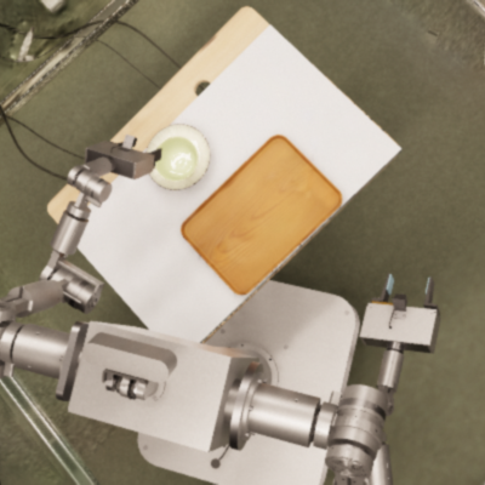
Q: What is the longest measurement of the brown tray?
A: Around 38 cm.
Q: What's the actual width across the brown tray?
A: Around 26 cm.
Q: How far off is the brown tray from whoever took this picture?
A: Around 232 cm.
Q: From this vantage point, how far off is the green bowl?
A: Around 238 cm.
